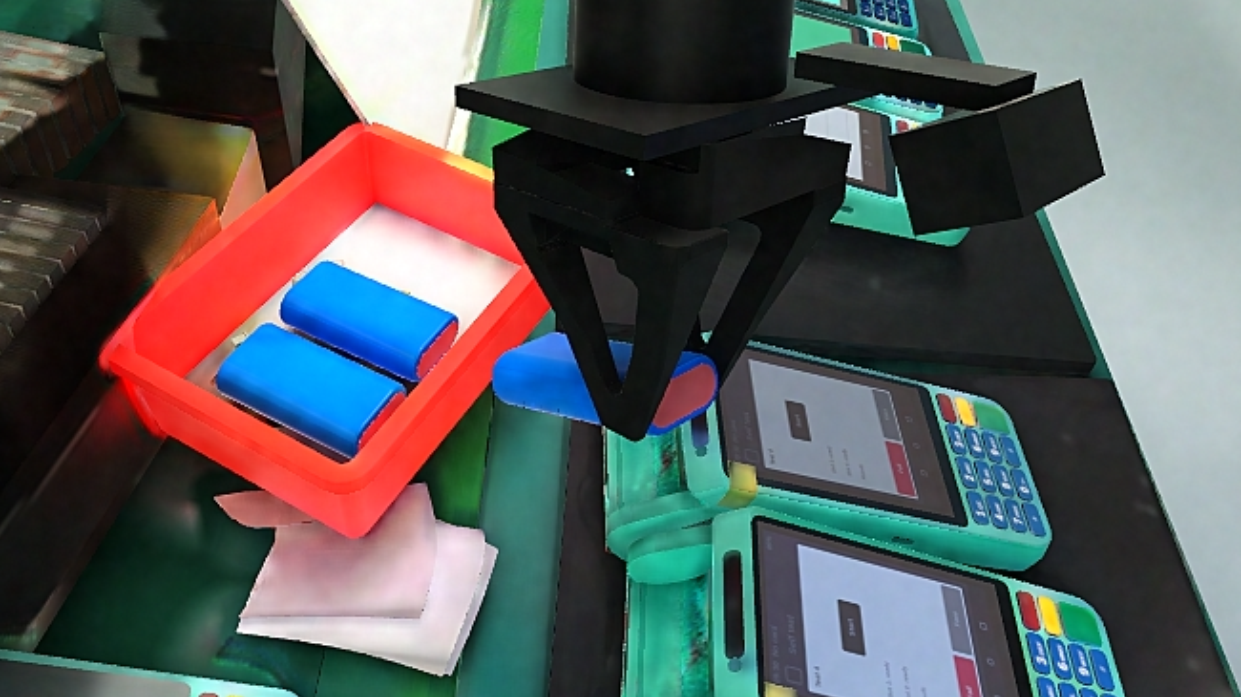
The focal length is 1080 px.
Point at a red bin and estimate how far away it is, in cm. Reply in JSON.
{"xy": [346, 182], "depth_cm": 50.5}
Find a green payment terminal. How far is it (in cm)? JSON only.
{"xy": [955, 650], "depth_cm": 36.4}
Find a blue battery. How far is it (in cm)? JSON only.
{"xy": [417, 325], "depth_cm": 44.2}
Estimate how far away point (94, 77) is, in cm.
50.5
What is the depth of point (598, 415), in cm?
31.6
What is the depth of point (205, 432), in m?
0.42
